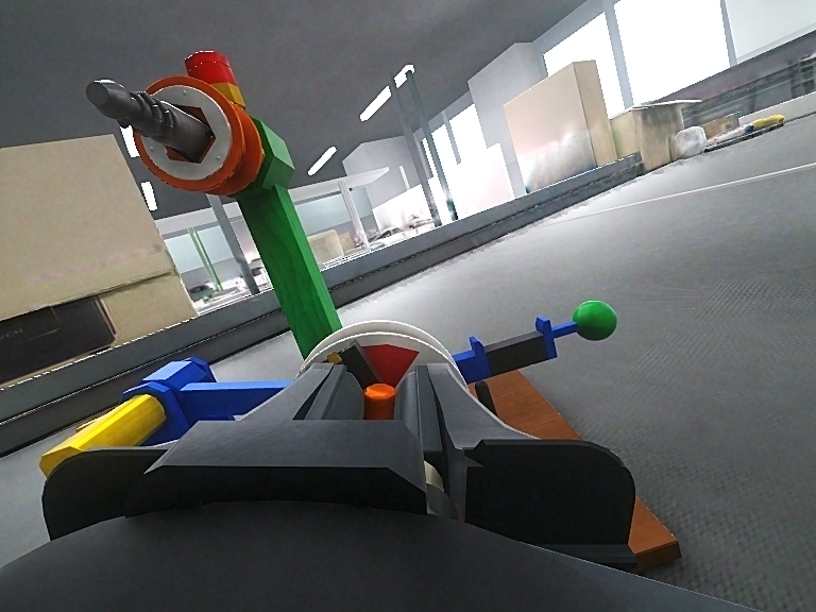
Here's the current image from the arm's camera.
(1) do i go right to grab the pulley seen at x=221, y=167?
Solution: no
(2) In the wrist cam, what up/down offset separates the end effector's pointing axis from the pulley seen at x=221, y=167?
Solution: up 7.4 cm
